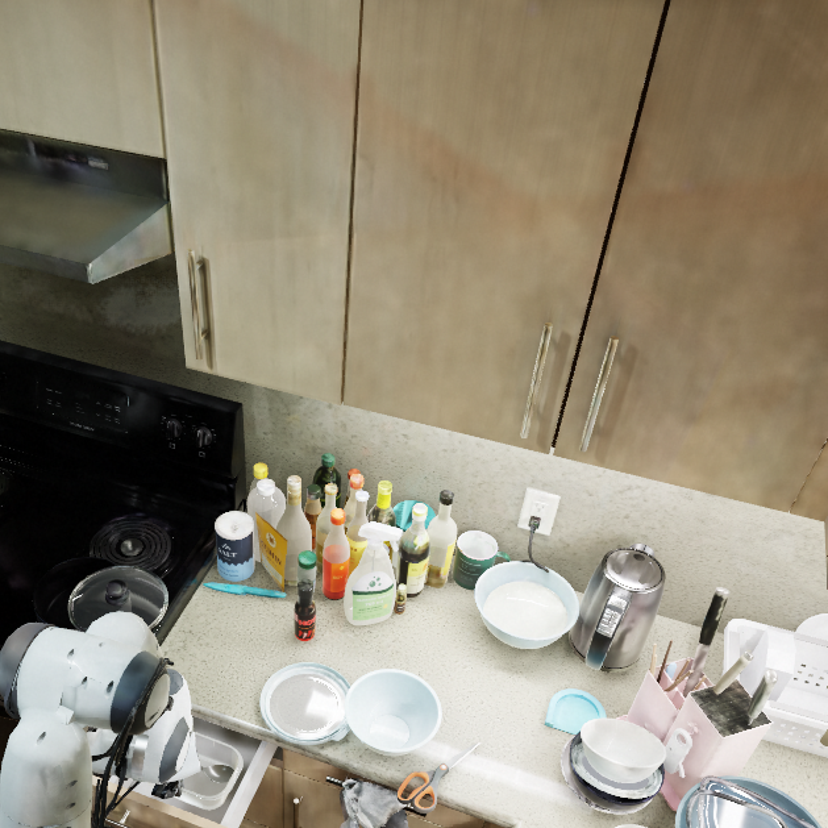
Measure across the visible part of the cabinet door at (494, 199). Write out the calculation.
Physical span ~ 35.9 cm
Edge pixels: (355, 166), (606, 227)
Span in pixels = sqrt((606 - 355)**2 + (227 - 166)**2) = 258 px
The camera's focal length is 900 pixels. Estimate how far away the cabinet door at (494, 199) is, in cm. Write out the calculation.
Depth = focal length * physical span / span in pixels = 900 * 35.9 / 258 = 125.2 cm
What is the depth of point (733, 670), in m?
1.53
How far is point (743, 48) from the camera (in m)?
1.03
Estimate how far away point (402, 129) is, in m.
1.23
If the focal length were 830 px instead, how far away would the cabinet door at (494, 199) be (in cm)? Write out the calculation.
Depth = focal length * physical span / span in pixels = 830 * 35.9 / 258 = 115.5 cm
